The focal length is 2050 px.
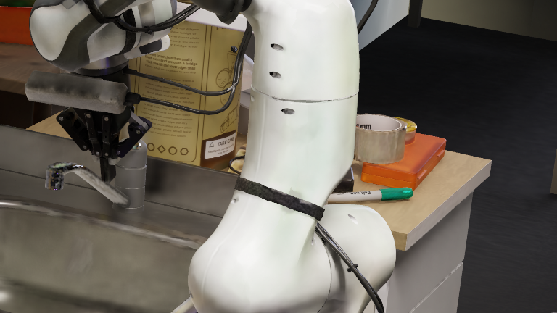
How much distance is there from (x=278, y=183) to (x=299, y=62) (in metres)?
0.13

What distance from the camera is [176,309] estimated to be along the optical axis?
2.40 m

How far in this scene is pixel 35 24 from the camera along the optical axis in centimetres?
242.6

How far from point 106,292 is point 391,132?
512mm

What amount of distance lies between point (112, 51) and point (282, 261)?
0.49 m

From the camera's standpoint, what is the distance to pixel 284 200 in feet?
6.79

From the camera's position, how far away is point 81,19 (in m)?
2.36

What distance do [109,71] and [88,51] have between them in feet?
0.51

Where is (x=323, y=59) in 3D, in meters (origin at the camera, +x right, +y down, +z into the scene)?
(0.044, -0.096, 2.043)

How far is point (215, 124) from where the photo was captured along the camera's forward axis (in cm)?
302.7

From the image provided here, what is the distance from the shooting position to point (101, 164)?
2.67m

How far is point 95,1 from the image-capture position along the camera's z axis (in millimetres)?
2332

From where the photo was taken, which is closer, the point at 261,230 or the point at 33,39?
the point at 261,230

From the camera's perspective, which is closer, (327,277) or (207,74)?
(327,277)

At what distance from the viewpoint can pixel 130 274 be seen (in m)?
2.82

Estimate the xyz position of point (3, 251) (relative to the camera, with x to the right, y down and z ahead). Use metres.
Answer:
(-0.386, 0.134, 2.879)

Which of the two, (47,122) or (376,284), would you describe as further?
(47,122)

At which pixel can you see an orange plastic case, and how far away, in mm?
(401, 176), 3051 mm
